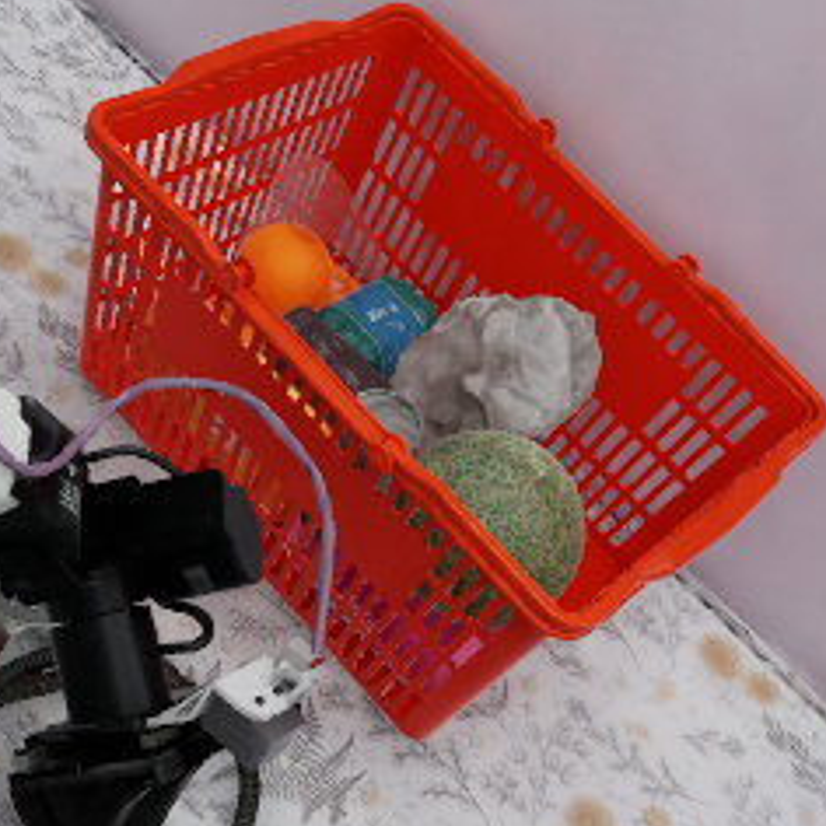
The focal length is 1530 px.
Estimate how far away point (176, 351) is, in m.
1.018
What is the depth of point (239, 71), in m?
1.040
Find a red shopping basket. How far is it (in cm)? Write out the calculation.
Pixel: (208, 89)
Edges: (173, 73), (636, 593)
Size in the image = √((636 − 173)² + (593 − 73)²) = 696 px
True size ≈ 45.2 cm
Depth = focal length × true size / size in the image = 1530 × 45.2 / 696 = 99.4 cm
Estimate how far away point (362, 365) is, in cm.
109.6
